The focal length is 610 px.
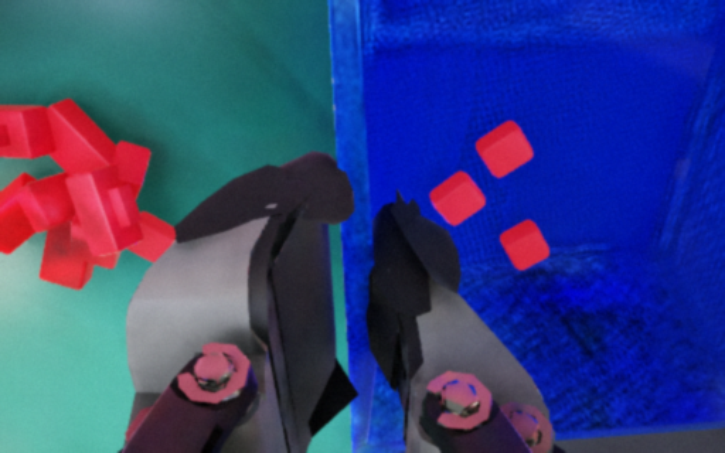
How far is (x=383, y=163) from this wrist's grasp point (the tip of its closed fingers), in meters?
0.042

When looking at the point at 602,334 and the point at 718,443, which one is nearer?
the point at 602,334

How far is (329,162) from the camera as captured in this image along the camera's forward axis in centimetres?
10.0

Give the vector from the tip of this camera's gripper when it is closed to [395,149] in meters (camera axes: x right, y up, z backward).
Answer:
(0.011, 0.021, -0.035)

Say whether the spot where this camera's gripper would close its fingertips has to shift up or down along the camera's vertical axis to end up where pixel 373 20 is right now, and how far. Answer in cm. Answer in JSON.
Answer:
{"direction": "up", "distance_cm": 5.0}

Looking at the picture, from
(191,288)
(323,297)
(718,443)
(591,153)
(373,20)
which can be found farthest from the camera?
(718,443)

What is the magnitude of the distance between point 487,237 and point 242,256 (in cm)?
11.5

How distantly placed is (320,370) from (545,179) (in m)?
0.093

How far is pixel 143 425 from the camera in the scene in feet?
0.233

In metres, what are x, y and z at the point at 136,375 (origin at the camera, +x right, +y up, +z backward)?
(-0.033, -0.022, -0.089)

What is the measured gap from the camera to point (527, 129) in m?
0.167

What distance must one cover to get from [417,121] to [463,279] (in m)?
0.055

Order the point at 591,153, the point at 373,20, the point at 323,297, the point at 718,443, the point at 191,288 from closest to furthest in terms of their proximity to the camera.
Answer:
the point at 191,288
the point at 323,297
the point at 373,20
the point at 591,153
the point at 718,443

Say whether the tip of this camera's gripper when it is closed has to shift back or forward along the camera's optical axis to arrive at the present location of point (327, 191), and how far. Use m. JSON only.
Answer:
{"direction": "back", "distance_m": 0.037}

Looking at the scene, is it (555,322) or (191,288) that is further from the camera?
(555,322)

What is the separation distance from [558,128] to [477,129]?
0.023m

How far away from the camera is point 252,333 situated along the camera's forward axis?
0.275 ft

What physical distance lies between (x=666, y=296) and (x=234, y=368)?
157mm

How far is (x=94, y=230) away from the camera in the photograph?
0.150 meters

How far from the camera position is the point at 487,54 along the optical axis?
0.506ft

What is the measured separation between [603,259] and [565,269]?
1.3cm

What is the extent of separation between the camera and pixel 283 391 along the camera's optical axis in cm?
10.0

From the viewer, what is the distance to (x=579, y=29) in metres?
0.154

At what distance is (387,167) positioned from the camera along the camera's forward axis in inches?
6.64

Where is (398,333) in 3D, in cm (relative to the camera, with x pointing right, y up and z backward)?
(0.6, -1.9, -10.7)

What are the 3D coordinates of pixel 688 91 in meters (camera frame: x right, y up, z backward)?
(0.088, 0.037, -0.167)
